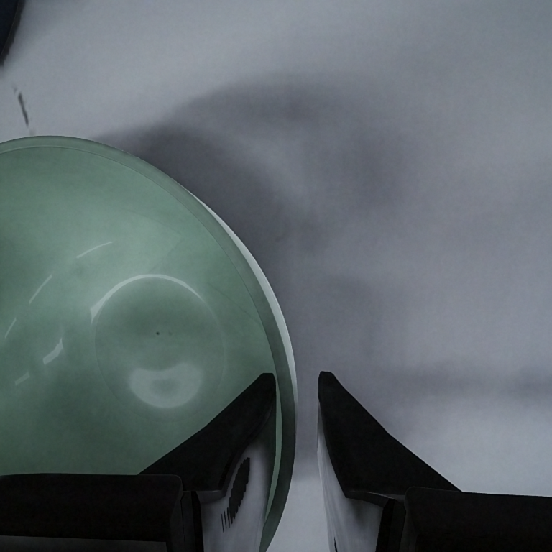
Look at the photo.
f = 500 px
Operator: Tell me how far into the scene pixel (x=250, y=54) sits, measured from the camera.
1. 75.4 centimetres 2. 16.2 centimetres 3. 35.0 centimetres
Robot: 2
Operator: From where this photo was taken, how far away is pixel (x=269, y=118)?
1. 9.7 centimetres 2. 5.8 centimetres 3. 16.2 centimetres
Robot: 3
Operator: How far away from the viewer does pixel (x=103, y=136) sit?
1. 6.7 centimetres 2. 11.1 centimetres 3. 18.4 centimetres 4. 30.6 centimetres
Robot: 3
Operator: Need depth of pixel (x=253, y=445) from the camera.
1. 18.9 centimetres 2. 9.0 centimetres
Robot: 2
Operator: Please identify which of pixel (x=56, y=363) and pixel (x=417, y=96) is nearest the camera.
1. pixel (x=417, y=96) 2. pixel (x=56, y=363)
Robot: 1
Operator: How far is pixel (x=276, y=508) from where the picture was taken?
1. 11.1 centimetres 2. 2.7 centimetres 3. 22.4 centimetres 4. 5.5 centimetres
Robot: 1
